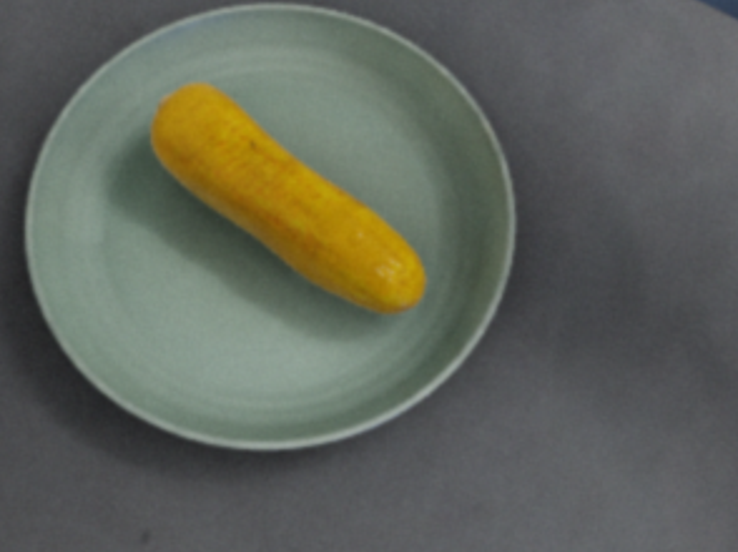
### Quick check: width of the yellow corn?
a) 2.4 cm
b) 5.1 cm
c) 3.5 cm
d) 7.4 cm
c

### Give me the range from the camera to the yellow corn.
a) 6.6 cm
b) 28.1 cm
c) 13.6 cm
b

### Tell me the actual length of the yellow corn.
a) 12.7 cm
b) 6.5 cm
a

